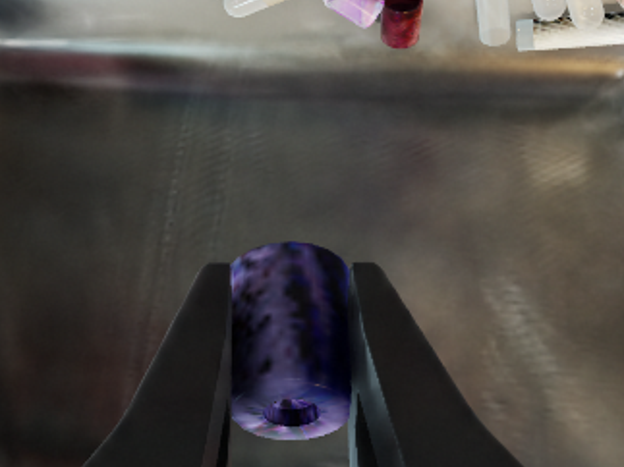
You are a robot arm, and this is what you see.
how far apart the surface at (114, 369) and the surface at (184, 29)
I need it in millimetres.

147

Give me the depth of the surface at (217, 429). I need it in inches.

4.0

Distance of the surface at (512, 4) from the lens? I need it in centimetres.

41.7

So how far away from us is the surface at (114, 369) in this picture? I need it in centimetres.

39.0

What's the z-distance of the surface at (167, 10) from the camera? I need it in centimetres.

43.8

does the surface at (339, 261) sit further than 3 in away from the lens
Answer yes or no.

yes

